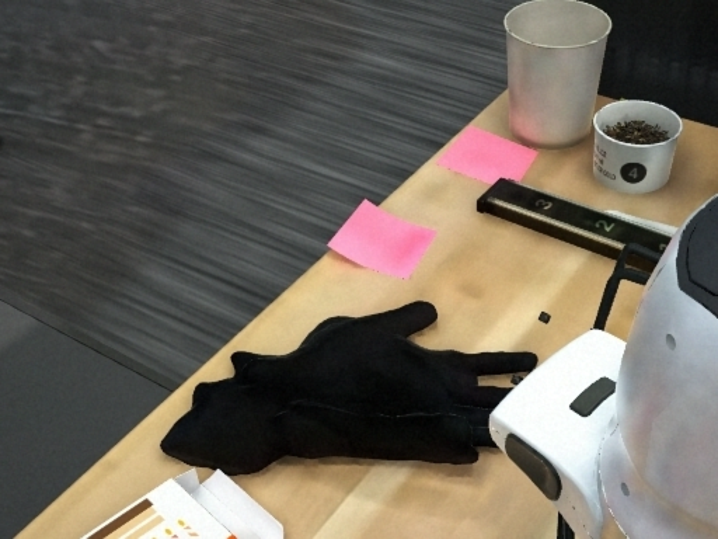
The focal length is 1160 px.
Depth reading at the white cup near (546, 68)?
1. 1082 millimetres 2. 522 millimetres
1
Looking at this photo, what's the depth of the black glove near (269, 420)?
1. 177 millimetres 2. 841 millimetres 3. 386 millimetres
2
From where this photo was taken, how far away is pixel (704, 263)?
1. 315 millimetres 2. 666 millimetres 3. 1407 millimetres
1
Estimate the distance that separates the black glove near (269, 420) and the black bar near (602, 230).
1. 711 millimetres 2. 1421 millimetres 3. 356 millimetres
3
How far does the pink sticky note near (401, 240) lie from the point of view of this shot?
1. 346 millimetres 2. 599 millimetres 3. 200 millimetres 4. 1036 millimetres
4
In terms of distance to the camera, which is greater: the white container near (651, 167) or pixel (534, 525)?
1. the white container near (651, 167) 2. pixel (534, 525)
1
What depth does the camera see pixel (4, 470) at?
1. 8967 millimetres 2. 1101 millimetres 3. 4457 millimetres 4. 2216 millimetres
4
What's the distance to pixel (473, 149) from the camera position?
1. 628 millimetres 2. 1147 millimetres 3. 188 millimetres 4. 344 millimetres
2
